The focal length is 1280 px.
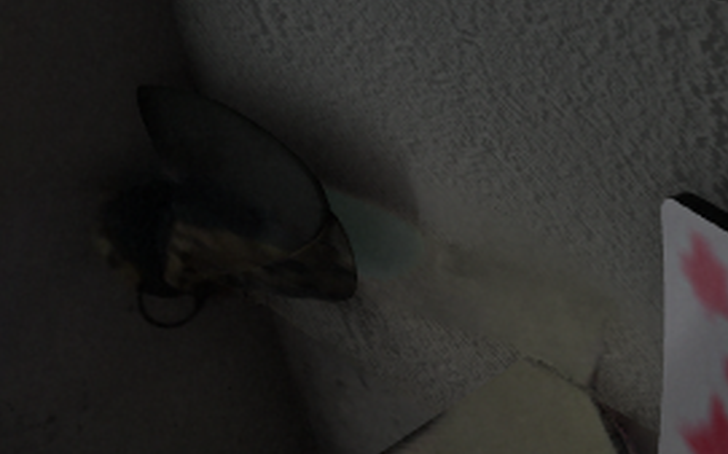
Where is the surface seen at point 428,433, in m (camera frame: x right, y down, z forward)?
(0.035, 0.112, 0.689)

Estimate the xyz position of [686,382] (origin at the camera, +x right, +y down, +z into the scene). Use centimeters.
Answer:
(13.9, 6.7, 54.6)

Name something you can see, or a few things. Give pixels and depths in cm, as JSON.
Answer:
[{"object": "phone", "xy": [721, 388], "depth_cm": 52.1}]

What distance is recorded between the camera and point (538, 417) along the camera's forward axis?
0.678m

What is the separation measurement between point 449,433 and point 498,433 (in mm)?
27

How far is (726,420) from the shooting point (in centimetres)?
52.4

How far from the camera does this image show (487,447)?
0.667 metres

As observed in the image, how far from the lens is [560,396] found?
2.262 ft

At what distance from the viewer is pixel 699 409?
0.541 m

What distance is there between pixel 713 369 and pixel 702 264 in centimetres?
4.8

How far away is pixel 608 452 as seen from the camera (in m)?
0.640

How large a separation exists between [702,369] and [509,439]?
16.2cm

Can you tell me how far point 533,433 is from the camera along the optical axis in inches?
26.28

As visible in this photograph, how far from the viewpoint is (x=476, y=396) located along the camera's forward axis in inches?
27.86
